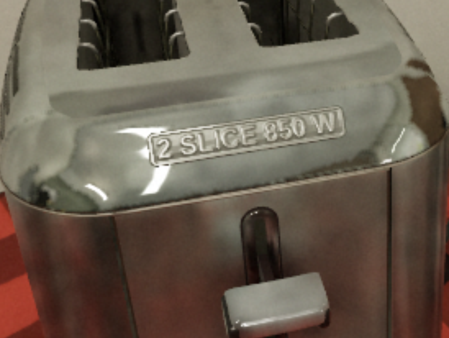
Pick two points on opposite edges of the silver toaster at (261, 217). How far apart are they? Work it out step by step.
Physical span: about 13.3 cm
Edge pixels: (22, 259), (447, 186)
Span in the image = sqrt((447 - 22)^2 + (259 - 186)^2) = 431 px
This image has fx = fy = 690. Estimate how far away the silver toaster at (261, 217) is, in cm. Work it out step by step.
Depth = focal length * physical span / span in the image = 690 * 13.3 / 431 = 21.3 cm
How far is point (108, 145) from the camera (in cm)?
18.7
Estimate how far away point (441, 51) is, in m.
0.66
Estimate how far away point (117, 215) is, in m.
0.19
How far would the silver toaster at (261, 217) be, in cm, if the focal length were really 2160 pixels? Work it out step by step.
Depth = focal length * physical span / span in the image = 2160 * 13.3 / 431 = 66.7 cm
